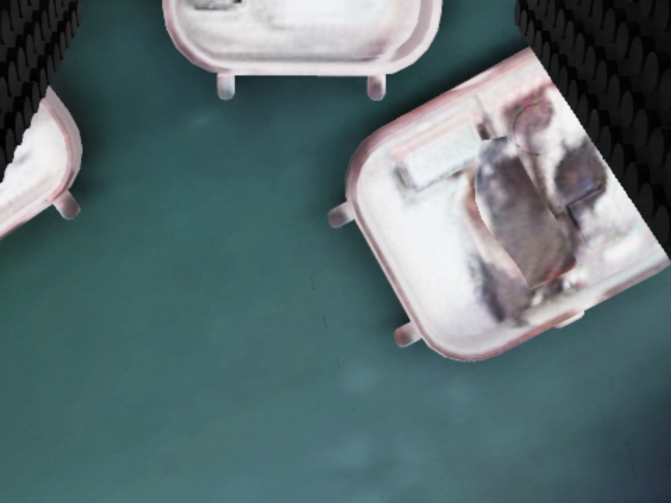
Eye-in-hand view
What's the depth of the point at column 295, row 122 in this frame in millimeters? Answer in a sentence. The point at column 295, row 122 has a depth from the camera of 161 mm.
I'd like to know the distance between the point at column 283, row 379 and the point at column 295, row 122. (Unit: millimeters) Answer in a sentence. The segment joining the point at column 283, row 379 and the point at column 295, row 122 has a length of 42 mm.
Along the viewing direction, how far away is the point at column 115, row 442 in millimeters? Answer in a sentence. The point at column 115, row 442 appears at a camera distance of 173 mm.
